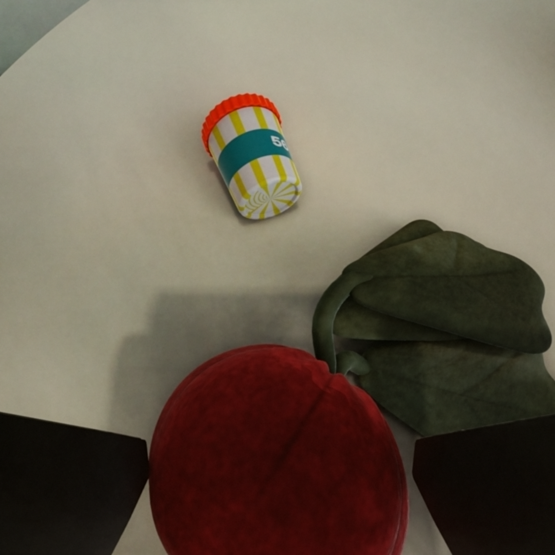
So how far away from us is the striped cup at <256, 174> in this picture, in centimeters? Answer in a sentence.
The estimated depth of the striped cup at <256, 174> from the camera is 16.0 centimeters.
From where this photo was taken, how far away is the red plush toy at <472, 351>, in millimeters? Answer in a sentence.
From where the picture was taken, the red plush toy at <472, 351> is about 141 millimeters away.
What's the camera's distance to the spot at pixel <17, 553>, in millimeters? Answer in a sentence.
The camera sees the spot at pixel <17, 553> at a depth of 49 millimeters.
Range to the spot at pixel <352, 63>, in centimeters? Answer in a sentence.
The spot at pixel <352, 63> lies at roughly 24.7 centimeters from the camera.
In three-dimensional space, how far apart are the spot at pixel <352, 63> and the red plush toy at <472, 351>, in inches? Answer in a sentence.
The distance from the spot at pixel <352, 63> to the red plush toy at <472, 351> is 8.4 inches.
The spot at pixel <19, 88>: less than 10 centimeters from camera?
No
